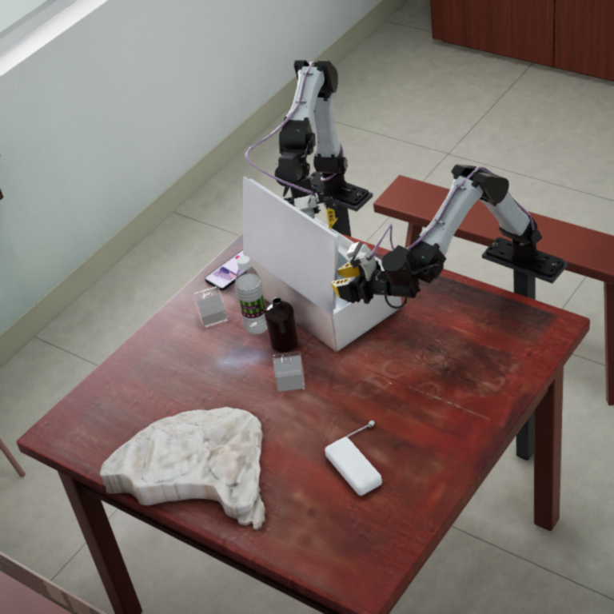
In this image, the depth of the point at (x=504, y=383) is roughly 2.9 m.
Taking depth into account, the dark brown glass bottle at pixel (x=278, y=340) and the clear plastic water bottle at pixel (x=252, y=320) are 0.1 m apart.
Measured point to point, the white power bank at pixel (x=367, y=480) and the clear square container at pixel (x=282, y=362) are 0.4 m apart.
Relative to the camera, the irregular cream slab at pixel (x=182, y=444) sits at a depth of 2.8 m.
